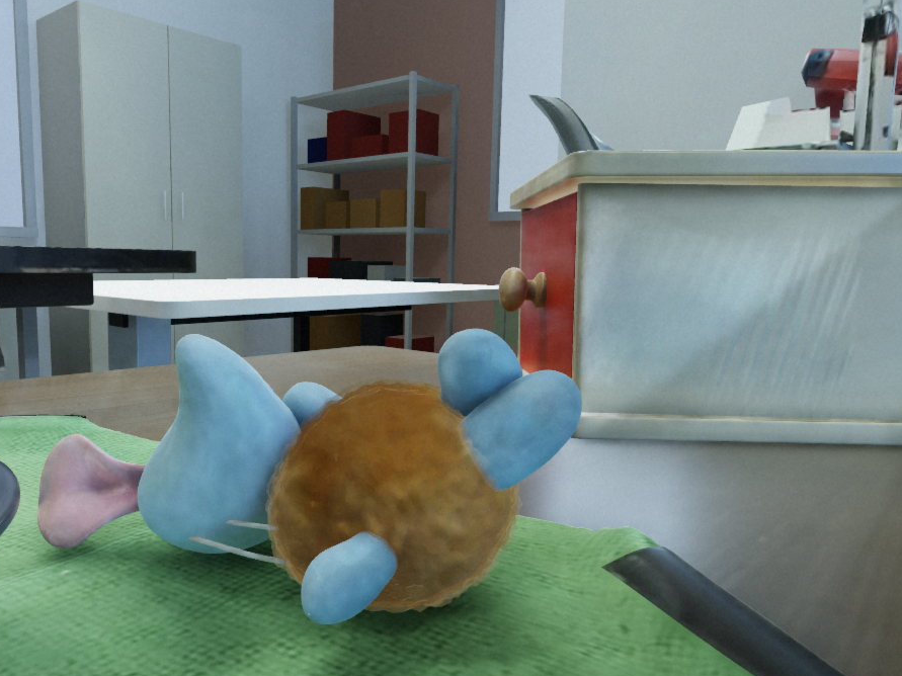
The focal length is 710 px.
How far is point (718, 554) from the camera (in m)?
0.170
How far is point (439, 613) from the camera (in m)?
0.130
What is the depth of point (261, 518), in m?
0.139
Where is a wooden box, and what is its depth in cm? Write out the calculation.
Position in the image: (818, 284)
Edges: (725, 442), (731, 150)
Span in the image = √((731 − 725)² + (442 − 150)²) = 292 px
Physical span ≈ 11.2 cm
Depth = focal length × physical span / span in the image = 710 × 11.2 / 292 = 27.2 cm
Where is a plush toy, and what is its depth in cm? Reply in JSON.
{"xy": [352, 509], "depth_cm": 11.8}
